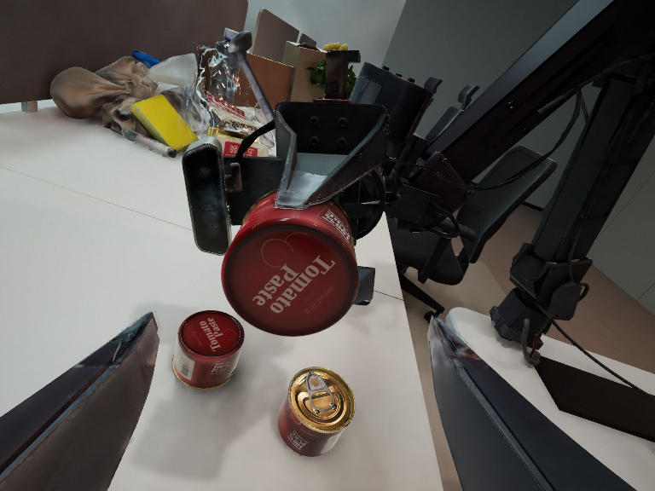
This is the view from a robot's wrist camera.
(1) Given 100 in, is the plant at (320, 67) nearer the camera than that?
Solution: Yep
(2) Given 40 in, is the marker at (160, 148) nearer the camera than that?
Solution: Yep
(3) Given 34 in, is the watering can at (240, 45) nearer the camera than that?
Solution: Yep
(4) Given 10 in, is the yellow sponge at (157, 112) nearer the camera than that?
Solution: Nope
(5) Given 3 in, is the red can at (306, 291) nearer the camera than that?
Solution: Nope
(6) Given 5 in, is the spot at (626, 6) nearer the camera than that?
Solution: Nope
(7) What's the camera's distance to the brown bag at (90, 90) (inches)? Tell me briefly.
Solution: Somewhere near 23.5 in.
